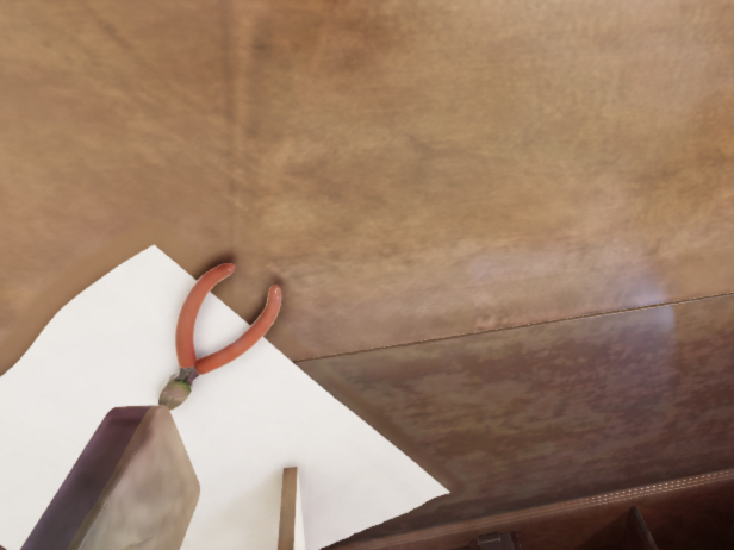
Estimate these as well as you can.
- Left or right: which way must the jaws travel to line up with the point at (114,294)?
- Left
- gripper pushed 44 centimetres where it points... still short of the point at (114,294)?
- No
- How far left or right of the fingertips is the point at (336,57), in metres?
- Left by 0.058 metres
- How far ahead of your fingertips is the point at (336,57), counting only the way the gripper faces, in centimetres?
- 21.8 centimetres
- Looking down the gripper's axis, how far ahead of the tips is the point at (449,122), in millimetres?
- 228 millimetres
